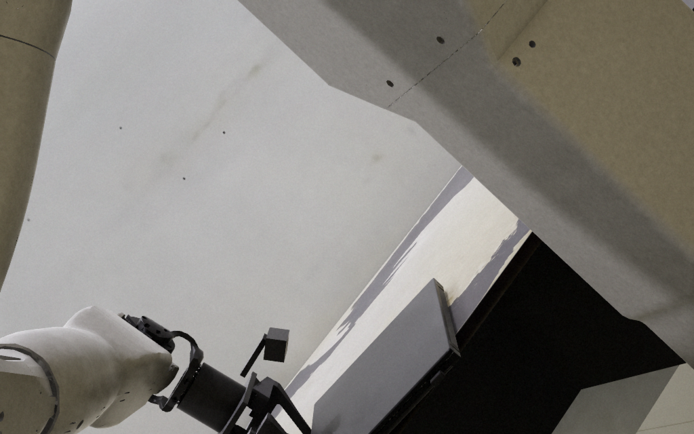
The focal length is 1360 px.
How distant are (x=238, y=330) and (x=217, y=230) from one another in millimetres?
147

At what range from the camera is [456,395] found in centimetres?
196.3

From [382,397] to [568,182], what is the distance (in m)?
0.346

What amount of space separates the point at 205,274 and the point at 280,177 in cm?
19.0

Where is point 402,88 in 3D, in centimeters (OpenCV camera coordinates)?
(4.8, -11.1, 118.2)

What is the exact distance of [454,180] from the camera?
2097 mm

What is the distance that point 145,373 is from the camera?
1340 mm

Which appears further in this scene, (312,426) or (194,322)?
(194,322)

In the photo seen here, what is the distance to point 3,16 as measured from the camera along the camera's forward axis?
0.988 meters

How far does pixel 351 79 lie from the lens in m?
1.223

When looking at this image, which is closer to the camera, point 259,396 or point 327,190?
point 259,396

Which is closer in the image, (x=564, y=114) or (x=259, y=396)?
(x=564, y=114)

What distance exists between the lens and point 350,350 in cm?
177.4

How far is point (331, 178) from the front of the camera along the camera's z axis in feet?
6.736

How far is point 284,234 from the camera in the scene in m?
2.004

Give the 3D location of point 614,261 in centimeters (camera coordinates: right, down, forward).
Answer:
(23.1, 3.8, 118.0)

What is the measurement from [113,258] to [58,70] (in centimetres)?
27.7

